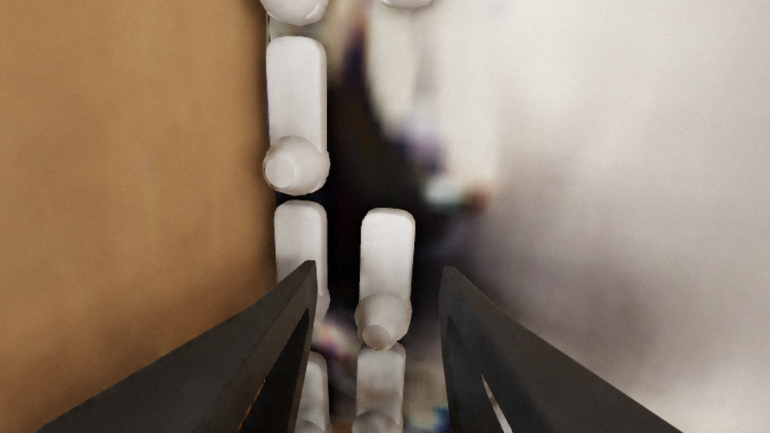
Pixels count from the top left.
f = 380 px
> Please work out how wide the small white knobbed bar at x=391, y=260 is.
1.7 centimeters
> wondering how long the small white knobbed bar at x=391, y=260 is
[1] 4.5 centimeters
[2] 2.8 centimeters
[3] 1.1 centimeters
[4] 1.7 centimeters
[1]
